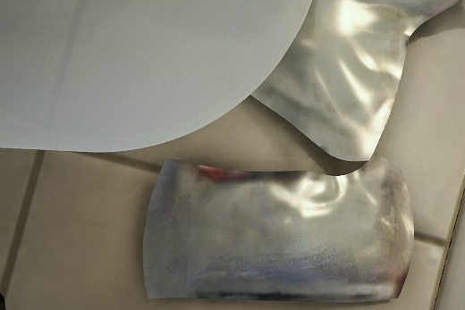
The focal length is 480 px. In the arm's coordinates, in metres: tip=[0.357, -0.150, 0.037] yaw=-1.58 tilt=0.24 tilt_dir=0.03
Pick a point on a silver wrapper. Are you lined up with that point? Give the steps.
Silver wrapper: pixel (221, 218)
Spot straight below the gripper: (286, 268)
Gap right in the picture ≈ -0.016 m
Gap up in the picture ≈ 0.012 m
Picture right, in the arm's axes = (cos(yaw), sin(yaw)) = (cos(-1.58), sin(-1.58)) = (-0.009, -1.000)
Picture up, in the arm's axes = (-sin(yaw), cos(yaw)) = (1.000, -0.009)
Move = gap right × picture right + gap up × picture up = -0.016 × (-0.009, -1.000) + 0.012 × (1.000, -0.009) = (0.012, 0.016) m
Goal = tip + move = (0.357, -0.150) + (0.012, 0.016) = (0.369, -0.134) m
Length of the move = √(0.012² + 0.016²) = 0.02000 m
Lined up (within 0.02 m)? 0.02000 ≥ 0.02, so no
